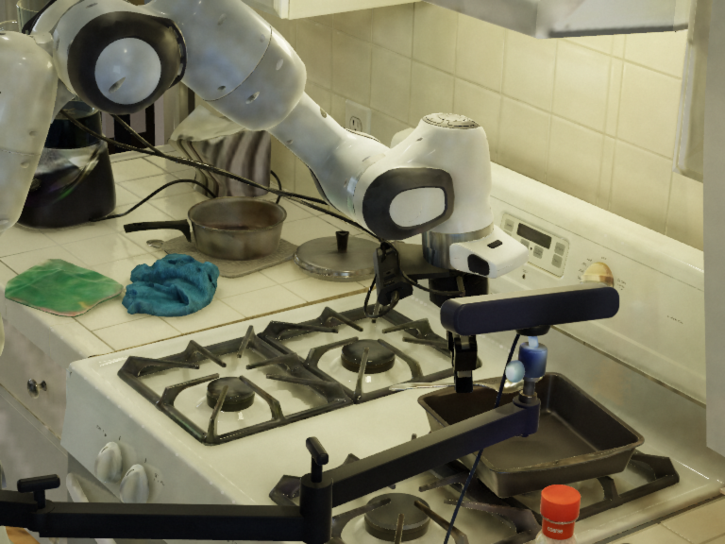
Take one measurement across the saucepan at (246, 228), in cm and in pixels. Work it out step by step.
Physical size ~ 14.7 cm
Edge pixels: (192, 228), (282, 228)
Size in the image = 282 - 192 = 90 px
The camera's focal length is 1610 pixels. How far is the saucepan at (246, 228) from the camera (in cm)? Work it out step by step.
Depth = focal length * physical size / size in the image = 1610 * 14.7 / 90 = 263.0 cm
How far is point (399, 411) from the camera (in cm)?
219.6
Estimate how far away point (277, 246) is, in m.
2.674
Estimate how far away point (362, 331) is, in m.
2.377
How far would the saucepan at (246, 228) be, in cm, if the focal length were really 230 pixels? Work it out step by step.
Depth = focal length * physical size / size in the image = 230 * 14.7 / 90 = 37.6 cm
